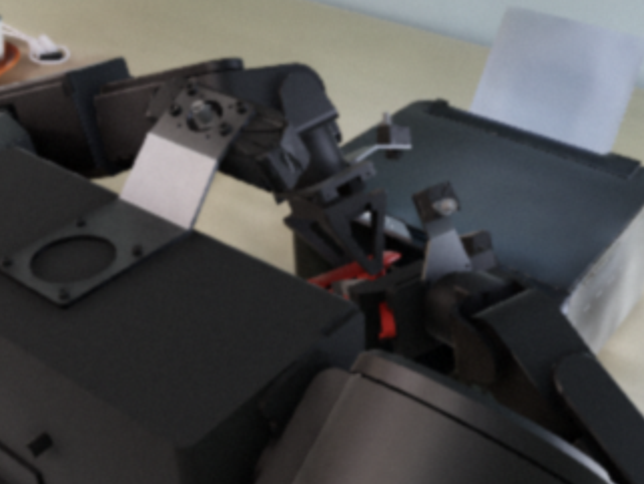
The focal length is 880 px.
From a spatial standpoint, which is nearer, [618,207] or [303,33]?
[618,207]

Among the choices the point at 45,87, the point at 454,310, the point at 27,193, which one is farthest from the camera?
the point at 45,87

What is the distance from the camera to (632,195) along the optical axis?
1.009 meters

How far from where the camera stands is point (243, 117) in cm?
46.0

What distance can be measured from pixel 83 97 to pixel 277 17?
50.10 inches

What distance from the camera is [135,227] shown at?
0.455 meters

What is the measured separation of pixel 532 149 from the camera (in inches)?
43.63

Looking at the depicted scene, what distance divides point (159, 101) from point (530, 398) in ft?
1.053

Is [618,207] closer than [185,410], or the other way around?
[185,410]

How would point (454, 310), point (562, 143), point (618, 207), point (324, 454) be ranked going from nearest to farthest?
point (324, 454) → point (454, 310) → point (618, 207) → point (562, 143)

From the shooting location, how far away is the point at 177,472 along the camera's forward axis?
34.5 centimetres

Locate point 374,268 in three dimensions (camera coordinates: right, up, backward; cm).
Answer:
(4.9, -2.4, -82.2)

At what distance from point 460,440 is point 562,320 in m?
0.336

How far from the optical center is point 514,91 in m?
1.204

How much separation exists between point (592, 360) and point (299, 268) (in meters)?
0.558

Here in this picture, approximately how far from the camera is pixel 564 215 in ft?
3.219

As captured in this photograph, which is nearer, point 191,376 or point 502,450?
point 502,450

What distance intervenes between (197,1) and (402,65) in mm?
616

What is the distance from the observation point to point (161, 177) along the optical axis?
46.7 centimetres

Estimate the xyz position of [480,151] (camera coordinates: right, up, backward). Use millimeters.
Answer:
(203, 116, -1109)

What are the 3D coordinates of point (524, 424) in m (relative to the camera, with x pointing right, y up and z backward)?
(0.075, -0.067, -0.321)

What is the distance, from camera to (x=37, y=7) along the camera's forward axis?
6.896 ft

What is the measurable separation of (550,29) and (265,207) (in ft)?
1.619
